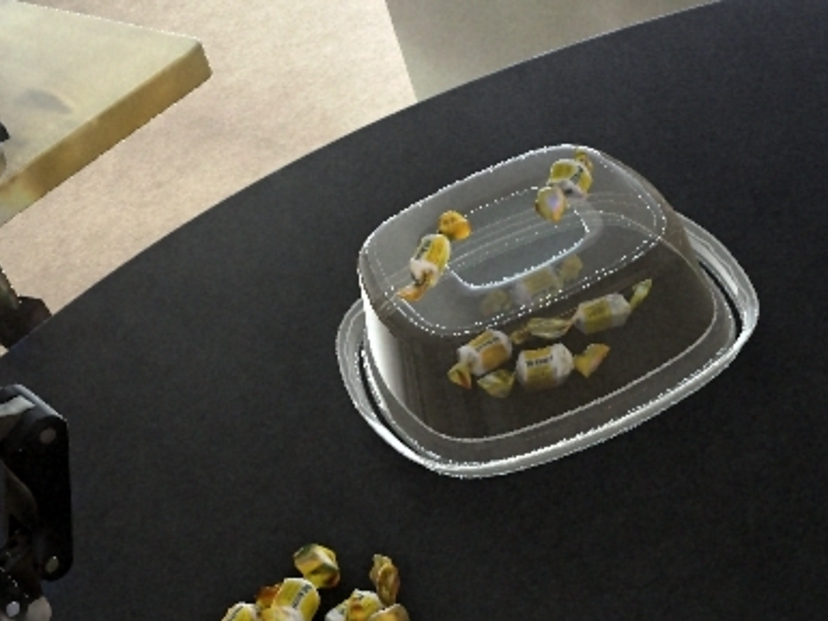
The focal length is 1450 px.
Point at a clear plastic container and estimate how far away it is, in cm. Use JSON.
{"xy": [510, 385], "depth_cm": 61.3}
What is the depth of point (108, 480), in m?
0.73
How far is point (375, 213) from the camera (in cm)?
82.2
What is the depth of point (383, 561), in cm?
59.4
